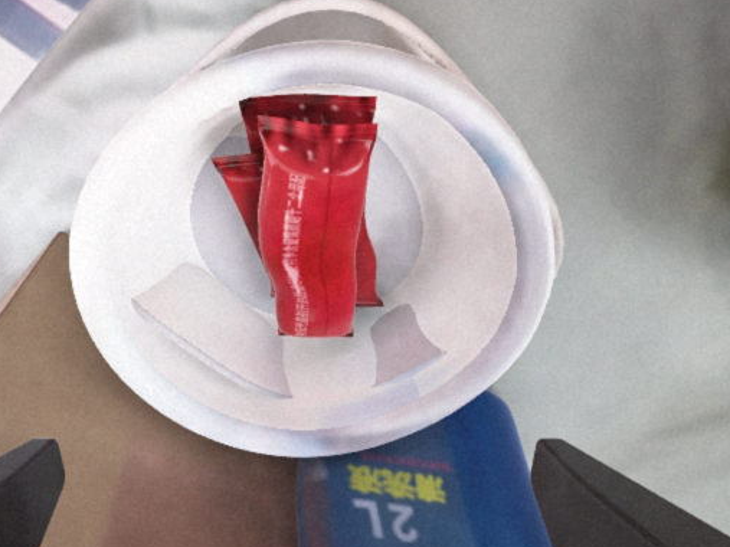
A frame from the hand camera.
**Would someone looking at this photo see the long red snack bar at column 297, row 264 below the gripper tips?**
no

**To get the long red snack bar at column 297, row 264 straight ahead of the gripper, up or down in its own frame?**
down

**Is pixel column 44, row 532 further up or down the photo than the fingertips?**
down

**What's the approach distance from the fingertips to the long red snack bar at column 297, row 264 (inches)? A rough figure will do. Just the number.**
5

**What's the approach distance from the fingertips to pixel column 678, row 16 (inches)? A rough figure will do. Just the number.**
7

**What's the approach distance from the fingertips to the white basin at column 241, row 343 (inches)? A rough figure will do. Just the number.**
7

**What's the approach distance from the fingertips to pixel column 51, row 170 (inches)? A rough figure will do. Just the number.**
8

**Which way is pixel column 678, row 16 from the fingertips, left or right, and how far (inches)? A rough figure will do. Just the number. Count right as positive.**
6

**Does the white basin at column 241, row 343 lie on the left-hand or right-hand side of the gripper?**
left

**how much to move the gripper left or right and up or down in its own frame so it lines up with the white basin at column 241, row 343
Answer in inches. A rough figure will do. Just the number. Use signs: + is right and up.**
-1, -3

